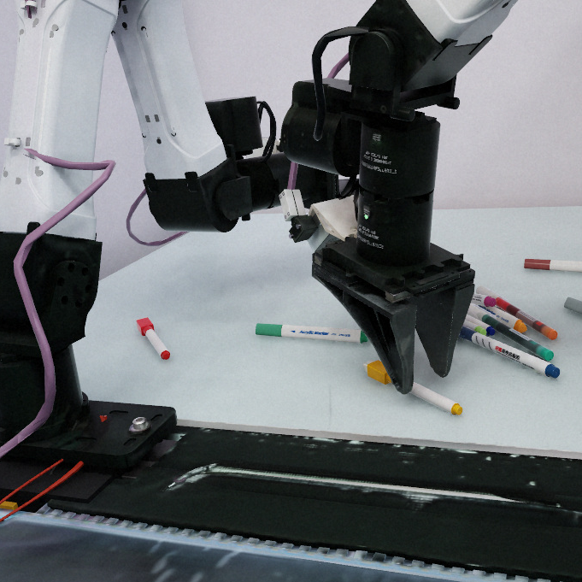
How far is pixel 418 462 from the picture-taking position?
0.515 metres

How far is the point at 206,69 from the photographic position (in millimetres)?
1311

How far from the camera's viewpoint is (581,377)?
1.998 feet

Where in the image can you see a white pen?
(551,369)

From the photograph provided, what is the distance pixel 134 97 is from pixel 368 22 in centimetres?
26.4

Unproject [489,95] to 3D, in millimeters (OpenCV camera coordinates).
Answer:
(308, -304, 1145)

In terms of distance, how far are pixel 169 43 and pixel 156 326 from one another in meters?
0.325

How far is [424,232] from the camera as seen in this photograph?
0.559 meters

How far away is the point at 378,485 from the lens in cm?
49.6

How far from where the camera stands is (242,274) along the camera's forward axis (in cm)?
99.7

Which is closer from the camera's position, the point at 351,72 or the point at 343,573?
the point at 343,573

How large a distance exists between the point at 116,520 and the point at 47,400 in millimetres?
91

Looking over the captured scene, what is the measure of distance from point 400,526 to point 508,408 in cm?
17.0

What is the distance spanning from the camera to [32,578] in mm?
453

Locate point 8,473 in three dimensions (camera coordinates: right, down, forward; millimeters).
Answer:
(-200, 129, 562)

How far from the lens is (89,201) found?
58.2cm

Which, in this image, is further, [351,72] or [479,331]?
[479,331]

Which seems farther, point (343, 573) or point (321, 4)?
point (321, 4)

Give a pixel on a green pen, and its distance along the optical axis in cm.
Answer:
(501,327), 70.2 cm
